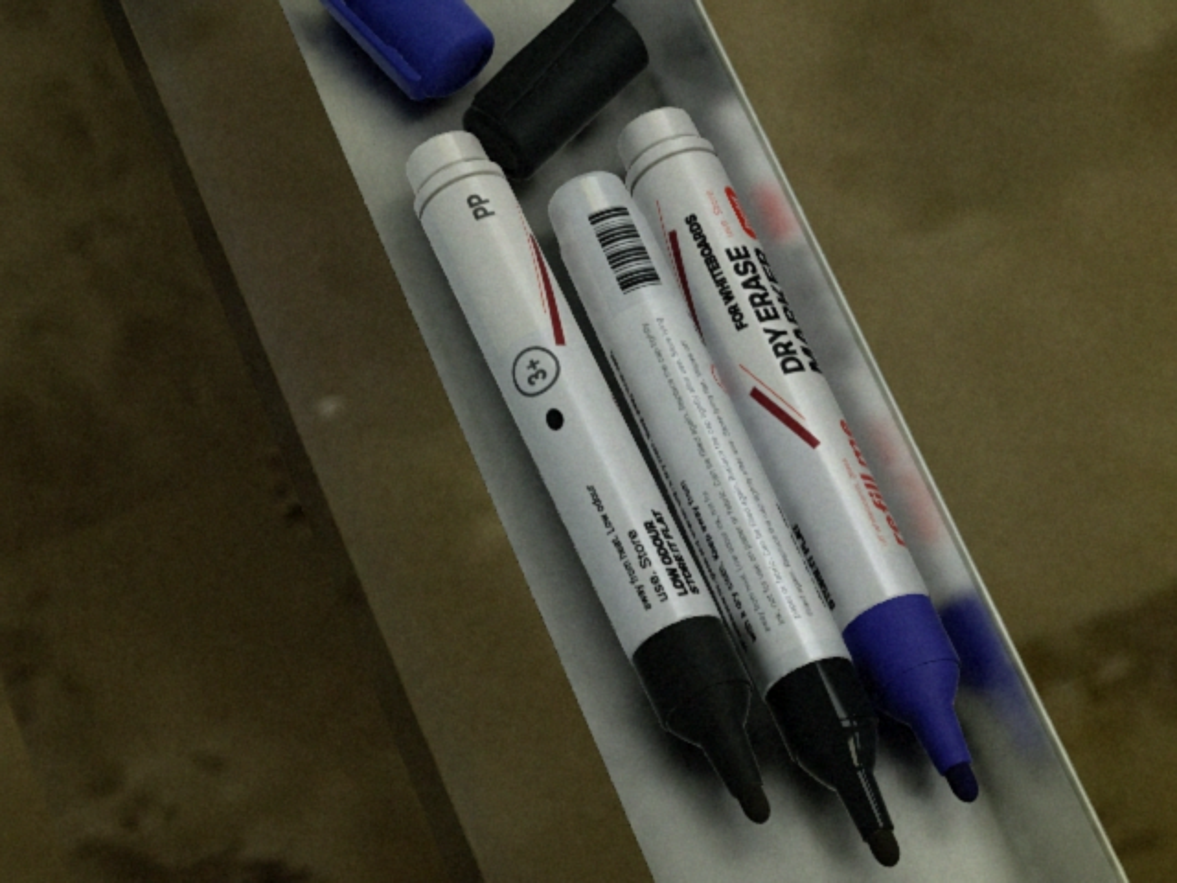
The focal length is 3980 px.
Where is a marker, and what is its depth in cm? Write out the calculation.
Pixel: (762, 539)
Opposite edges: (691, 542), (777, 501)
Apparent size = sqrt((777 - 691)^2 + (542 - 501)^2) = 95 px
Physical size: about 1.5 cm
Depth = focal length * physical size / apparent size = 3980 * 1.5 / 95 = 62.8 cm
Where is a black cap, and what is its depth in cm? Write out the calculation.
Pixel: (587, 59)
Opposite edges: (522, 48), (590, 121)
Apparent size = sqrt((590 - 522)^2 + (121 - 48)^2) = 100 px
Physical size: about 1.7 cm
Depth = focal length * physical size / apparent size = 3980 * 1.7 / 100 = 67.7 cm
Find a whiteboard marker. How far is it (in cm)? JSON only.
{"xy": [867, 609], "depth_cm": 61.2}
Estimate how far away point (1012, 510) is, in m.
1.533
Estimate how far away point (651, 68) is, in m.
0.676
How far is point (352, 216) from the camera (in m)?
1.618
